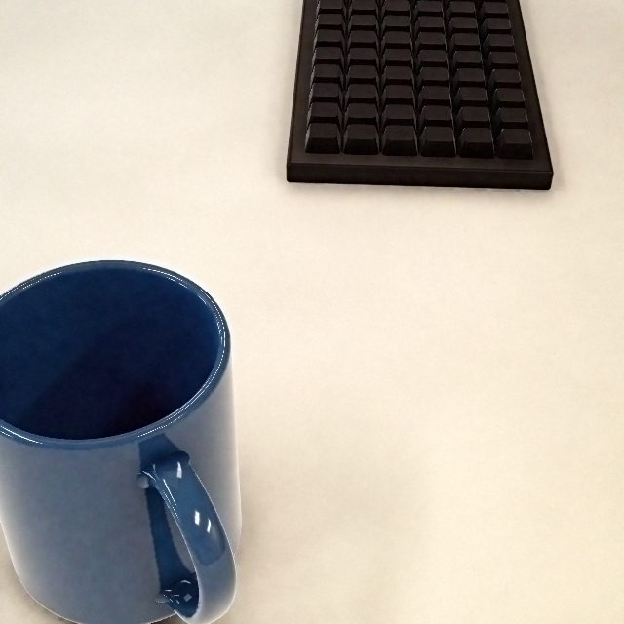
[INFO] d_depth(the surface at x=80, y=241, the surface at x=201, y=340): 15.7 cm
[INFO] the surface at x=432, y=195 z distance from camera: 54.5 cm
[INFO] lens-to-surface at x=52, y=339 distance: 37.0 cm
